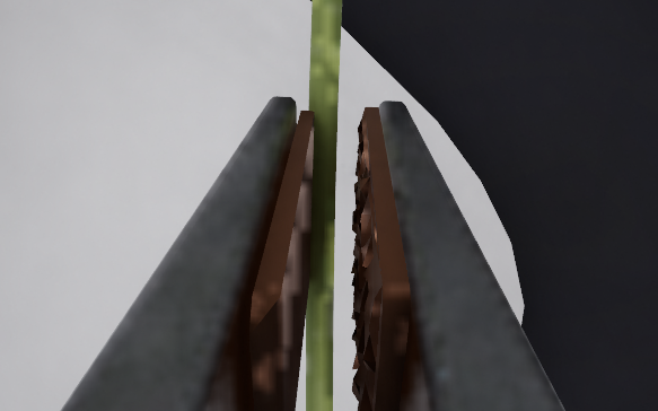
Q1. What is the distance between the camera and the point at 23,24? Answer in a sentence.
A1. The point at 23,24 appears at a camera distance of 183 mm.

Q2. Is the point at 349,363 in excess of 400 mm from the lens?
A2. no

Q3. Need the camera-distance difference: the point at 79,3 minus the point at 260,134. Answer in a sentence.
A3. Behind the point at 260,134, at a greater camera distance, sits the point at 79,3, by 117 mm.

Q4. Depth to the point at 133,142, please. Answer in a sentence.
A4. The camera sees the point at 133,142 at a depth of 183 mm.

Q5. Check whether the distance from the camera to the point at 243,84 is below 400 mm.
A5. yes

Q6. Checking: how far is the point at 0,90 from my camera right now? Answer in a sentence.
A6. The camera sees the point at 0,90 at a depth of 184 mm.

